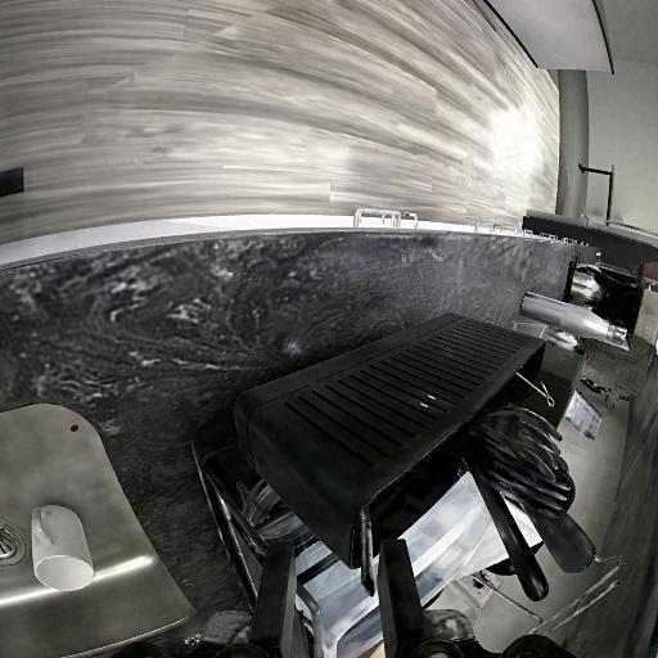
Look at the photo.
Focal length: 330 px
The shiny silver container near (587, 287) lies at roughly 1046 millimetres from the camera.
The direct distance between the shiny silver container near (587, 287) and the spot at (97, 620) works out to 1682 millimetres.
In this image, the depth of the black utensil near (575, 558) is roughly 93 millimetres.
The distance between the camera and the spot at (77, 116) comes out to 613 millimetres.
The 3D distance between the steel bottle near (567, 319) and the black utensil near (575, 558) comes to 652 millimetres.
The distance between the camera and the spot at (478, 355) comes out to 235 millimetres.
Seen from the camera, the steel bottle near (567, 319) lies at a depth of 590 millimetres.
The camera is separated from the spot at (175, 512) by 245 millimetres.
